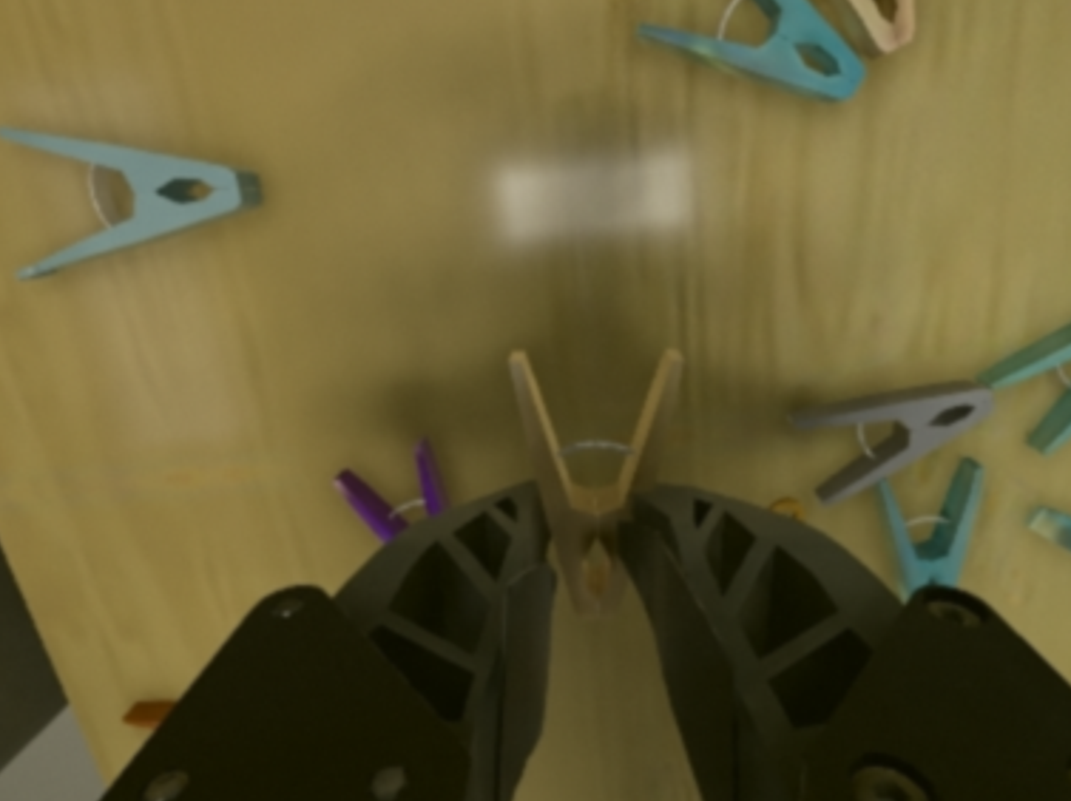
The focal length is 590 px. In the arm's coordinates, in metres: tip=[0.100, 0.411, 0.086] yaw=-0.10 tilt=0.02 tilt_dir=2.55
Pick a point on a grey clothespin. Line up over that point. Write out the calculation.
Grey clothespin: at (930, 404)
Going straight down, the gripper lands at: (591, 411)
Offset right in the image ≈ 0.096 m
Offset up in the image ≈ 0.007 m
Image right, in the arm's axes = (cos(yaw), sin(yaw)) = (cos(-0.10), sin(-0.10)) = (0.995, -0.100)
Image up, in the arm's axes = (-sin(yaw), cos(yaw)) = (0.100, 0.995)
Move = offset right · image right + offset up · image up = 0.096 · (0.995, -0.100) + 0.007 · (0.100, 0.995) = (0.096, -0.003) m
Goal = tip + move = (0.100, 0.411) + (0.096, -0.003) = (0.196, 0.408) m
Distance to move = √(0.096² + (-0.003)²) = 0.096 m
Lined up before moving (within 0.02 m)? 0.096 ≥ 0.02, so no
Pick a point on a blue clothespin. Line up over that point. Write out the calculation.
Blue clothespin: at (788, 7)
Going straight down, the gripper lands at: (591, 411)
Offset right in the image ≈ 0.045 m
Offset up in the image ≈ 0.105 m
Image right, in the arm's axes = (cos(yaw), sin(yaw)) = (cos(-0.10), sin(-0.10)) = (0.995, -0.100)
Image up, in the arm's axes = (-sin(yaw), cos(yaw)) = (0.100, 0.995)
Move = offset right · image right + offset up · image up = 0.045 · (0.995, -0.100) + 0.105 · (0.100, 0.995) = (0.055, 0.100) m
Goal = tip + move = (0.100, 0.411) + (0.055, 0.100) = (0.155, 0.511) m
Distance to move = √(0.055² + 0.100²) = 0.114 m
Lined up before moving (within 0.02 m)? 0.114 ≥ 0.02, so no
